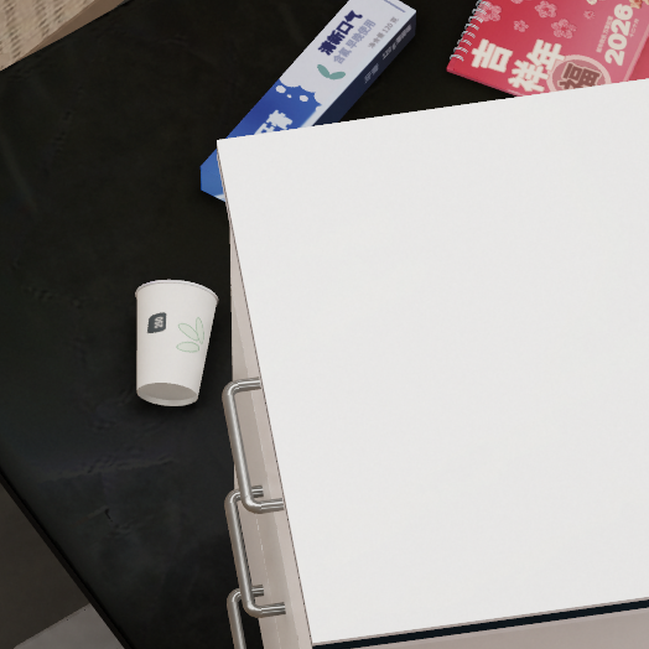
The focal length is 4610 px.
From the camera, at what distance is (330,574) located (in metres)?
3.04

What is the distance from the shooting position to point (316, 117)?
382.8 cm

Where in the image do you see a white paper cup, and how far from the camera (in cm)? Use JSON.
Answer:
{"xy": [169, 304], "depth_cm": 371.2}

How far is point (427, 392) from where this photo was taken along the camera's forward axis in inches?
122.18

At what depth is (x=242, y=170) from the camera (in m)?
3.19

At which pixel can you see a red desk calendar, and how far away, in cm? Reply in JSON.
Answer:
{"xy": [616, 25], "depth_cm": 390.9}

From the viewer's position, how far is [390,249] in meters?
3.16

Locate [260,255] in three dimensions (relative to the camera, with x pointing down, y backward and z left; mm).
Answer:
(-47, -3155, 44)

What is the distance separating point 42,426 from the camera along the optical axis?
3727 millimetres

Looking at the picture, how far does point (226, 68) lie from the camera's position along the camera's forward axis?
3896mm

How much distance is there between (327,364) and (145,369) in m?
0.61

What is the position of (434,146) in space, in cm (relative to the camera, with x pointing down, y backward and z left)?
(-12.3, -319.9, -7.6)

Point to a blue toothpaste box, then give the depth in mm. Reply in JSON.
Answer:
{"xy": [336, 89], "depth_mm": 3841}

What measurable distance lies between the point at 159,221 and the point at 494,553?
2.791 feet

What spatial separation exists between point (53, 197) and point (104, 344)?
14.7 cm

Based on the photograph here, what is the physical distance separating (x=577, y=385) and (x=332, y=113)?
31.12 inches

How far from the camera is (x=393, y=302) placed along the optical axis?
3137 mm
